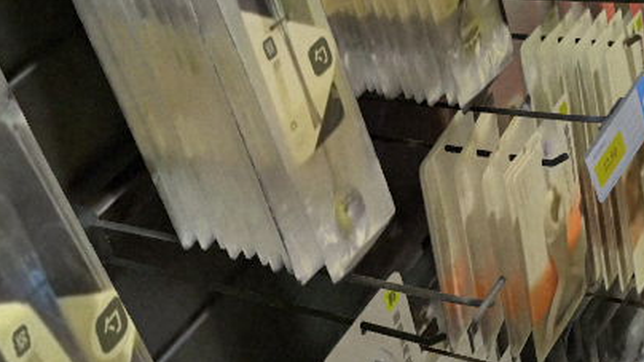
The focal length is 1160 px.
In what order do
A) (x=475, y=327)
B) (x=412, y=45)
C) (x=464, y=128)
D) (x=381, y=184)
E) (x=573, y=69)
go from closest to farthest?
(x=381, y=184) → (x=412, y=45) → (x=464, y=128) → (x=573, y=69) → (x=475, y=327)

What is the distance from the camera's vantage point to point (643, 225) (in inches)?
40.15

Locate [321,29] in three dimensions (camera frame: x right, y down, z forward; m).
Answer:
(0.000, -0.080, 0.606)

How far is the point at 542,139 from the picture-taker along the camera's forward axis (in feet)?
2.699

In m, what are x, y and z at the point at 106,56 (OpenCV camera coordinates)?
(-0.118, -0.068, 0.631)

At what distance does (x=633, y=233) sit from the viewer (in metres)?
1.007

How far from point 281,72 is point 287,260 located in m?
0.128

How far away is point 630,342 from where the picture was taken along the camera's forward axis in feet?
3.972

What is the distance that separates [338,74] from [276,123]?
0.187 ft

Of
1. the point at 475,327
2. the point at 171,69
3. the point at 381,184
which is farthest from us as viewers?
the point at 475,327

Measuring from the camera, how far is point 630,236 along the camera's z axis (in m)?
1.003

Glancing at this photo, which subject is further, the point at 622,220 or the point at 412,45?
the point at 622,220

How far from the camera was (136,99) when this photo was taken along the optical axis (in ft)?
2.095

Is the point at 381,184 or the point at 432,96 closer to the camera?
the point at 381,184

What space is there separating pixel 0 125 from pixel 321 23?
219 millimetres

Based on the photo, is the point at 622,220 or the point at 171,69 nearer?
the point at 171,69

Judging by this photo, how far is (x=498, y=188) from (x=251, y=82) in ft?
1.017

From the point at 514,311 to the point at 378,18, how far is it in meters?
0.273

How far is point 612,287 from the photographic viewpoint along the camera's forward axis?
1.237 meters

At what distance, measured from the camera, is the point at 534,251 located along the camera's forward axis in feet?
2.760

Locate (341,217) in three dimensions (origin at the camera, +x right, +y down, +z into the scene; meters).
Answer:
(0.011, 0.020, 0.640)

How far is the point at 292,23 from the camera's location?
585mm

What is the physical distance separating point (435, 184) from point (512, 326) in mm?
129
